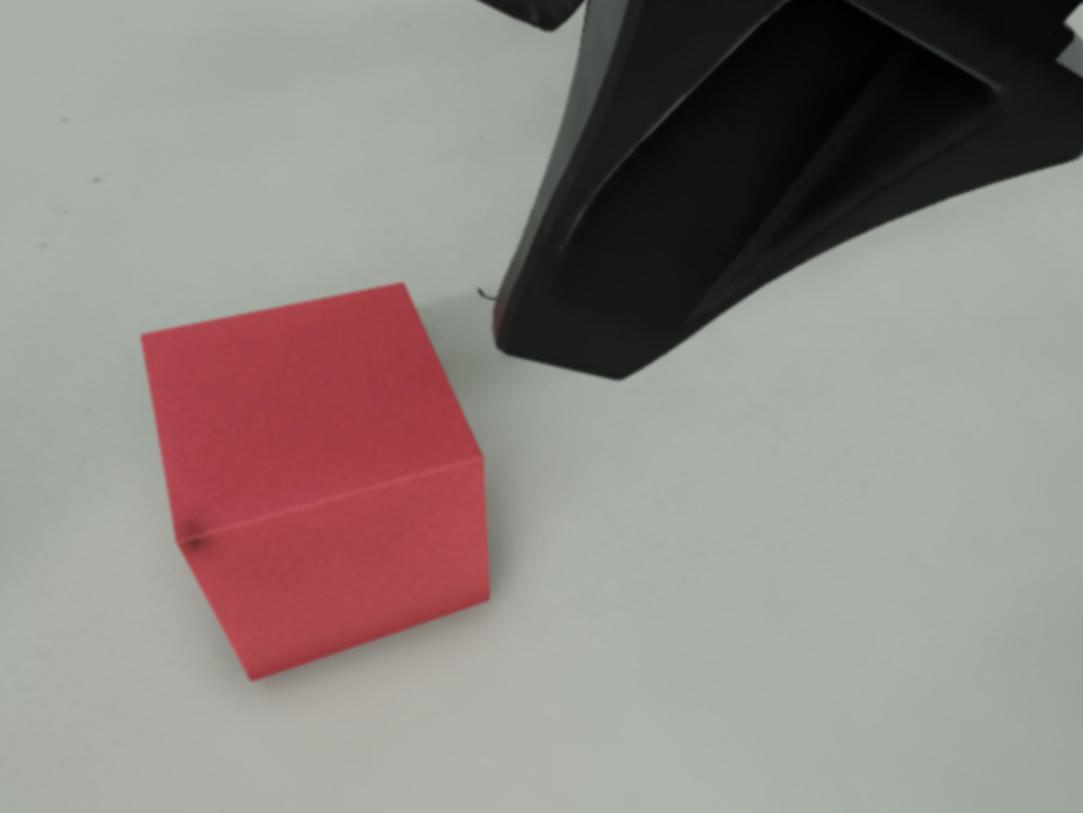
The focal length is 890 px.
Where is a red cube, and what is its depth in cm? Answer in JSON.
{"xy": [344, 428], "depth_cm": 15.8}
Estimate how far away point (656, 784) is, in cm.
17.4
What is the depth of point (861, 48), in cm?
9.1
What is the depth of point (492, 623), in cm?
19.2
